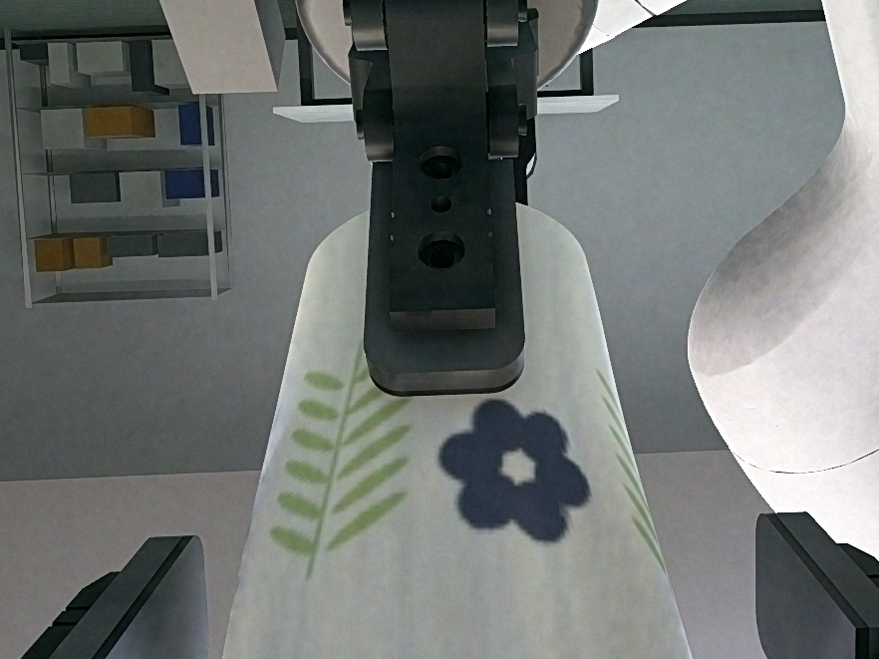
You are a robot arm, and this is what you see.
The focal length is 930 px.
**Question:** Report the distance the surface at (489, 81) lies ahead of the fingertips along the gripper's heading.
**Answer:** 0.3 in

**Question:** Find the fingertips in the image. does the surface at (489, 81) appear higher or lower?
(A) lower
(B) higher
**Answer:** (B) higher

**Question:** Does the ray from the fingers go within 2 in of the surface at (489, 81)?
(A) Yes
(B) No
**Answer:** (B) No

